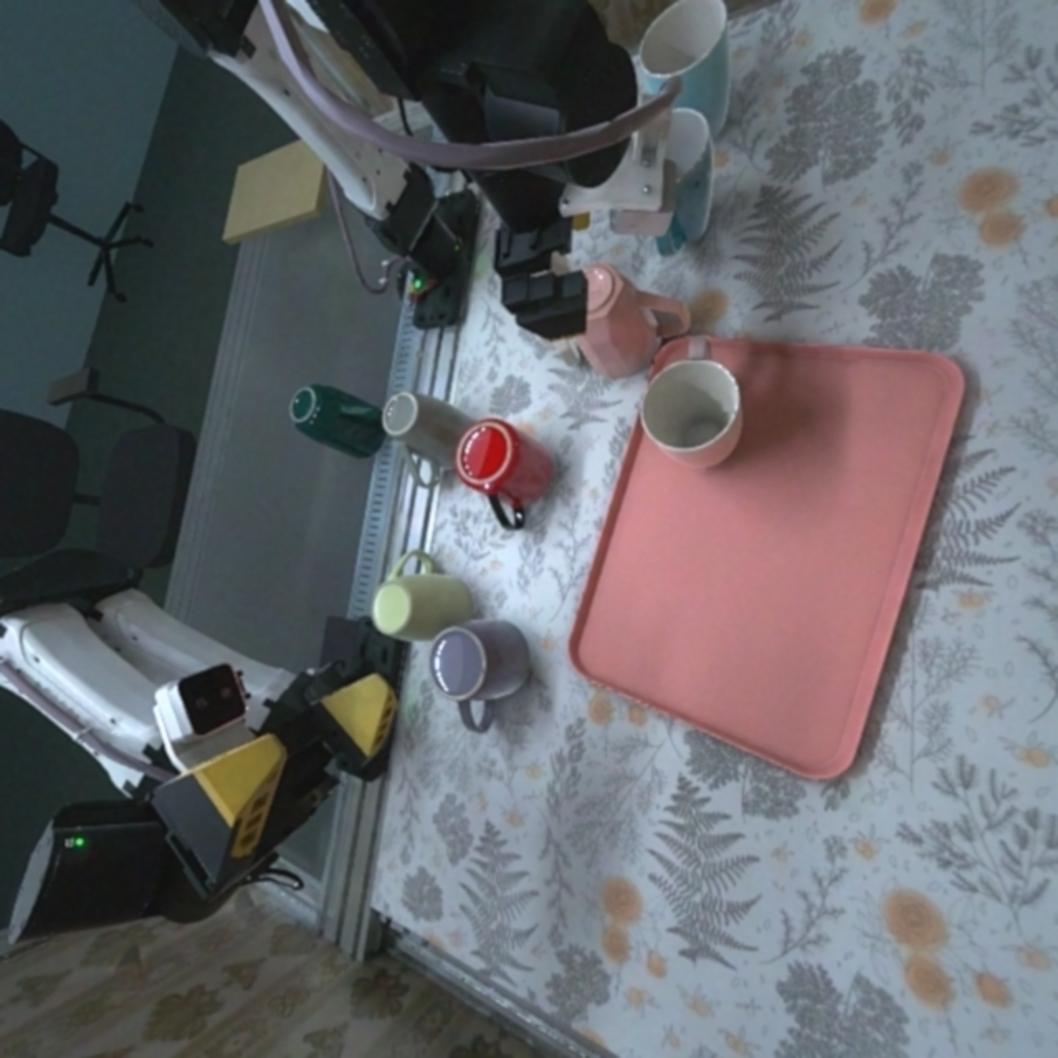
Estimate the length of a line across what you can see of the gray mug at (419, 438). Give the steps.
Physical size ≈ 8.9 cm
Edges: (408, 466), (437, 398)
Size in pixels = √((437 - 408)² + (466 - 398)²) = 74 px
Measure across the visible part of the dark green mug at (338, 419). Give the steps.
Physical size ≈ 7.7 cm
Edges: (327, 446), (350, 393)
Size in pixels = √((350 - 327)² + (446 - 393)²) = 58 px
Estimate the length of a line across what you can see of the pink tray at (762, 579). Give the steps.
Physical size ≈ 38.6 cm
Edges: (701, 730), (819, 344)
Size in pixels = √((819 - 701)² + (730 - 344)²) = 404 px
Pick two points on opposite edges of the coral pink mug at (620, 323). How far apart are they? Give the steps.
Physical size ≈ 9.8 cm
Edges: (596, 370), (639, 289)
Size in pixels = √((639 - 596)² + (370 - 289)²) = 92 px
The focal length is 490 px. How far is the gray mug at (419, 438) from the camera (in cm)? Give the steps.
Depth = focal length × physical size / size in pixels = 490 × 8.9 / 74 = 58.9 cm
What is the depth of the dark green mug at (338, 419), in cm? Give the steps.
Depth = focal length × physical size / size in pixels = 490 × 7.7 / 58 = 65.1 cm
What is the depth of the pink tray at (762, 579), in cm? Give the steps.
Depth = focal length × physical size / size in pixels = 490 × 38.6 / 404 = 46.8 cm
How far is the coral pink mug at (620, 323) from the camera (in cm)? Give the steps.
Depth = focal length × physical size / size in pixels = 490 × 9.8 / 92 = 52.2 cm
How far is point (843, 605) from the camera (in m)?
0.43
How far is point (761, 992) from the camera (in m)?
0.42
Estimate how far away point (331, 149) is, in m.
0.47
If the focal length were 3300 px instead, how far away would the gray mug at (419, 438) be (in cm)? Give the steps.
Depth = focal length × physical size / size in pixels = 3300 × 8.9 / 74 = 396.9 cm
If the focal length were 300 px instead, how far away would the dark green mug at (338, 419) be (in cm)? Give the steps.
Depth = focal length × physical size / size in pixels = 300 × 7.7 / 58 = 39.8 cm
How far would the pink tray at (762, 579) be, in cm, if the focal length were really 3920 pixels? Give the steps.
Depth = focal length × physical size / size in pixels = 3920 × 38.6 / 404 = 374.5 cm
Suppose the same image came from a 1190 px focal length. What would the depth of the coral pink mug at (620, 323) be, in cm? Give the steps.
Depth = focal length × physical size / size in pixels = 1190 × 9.8 / 92 = 126.8 cm
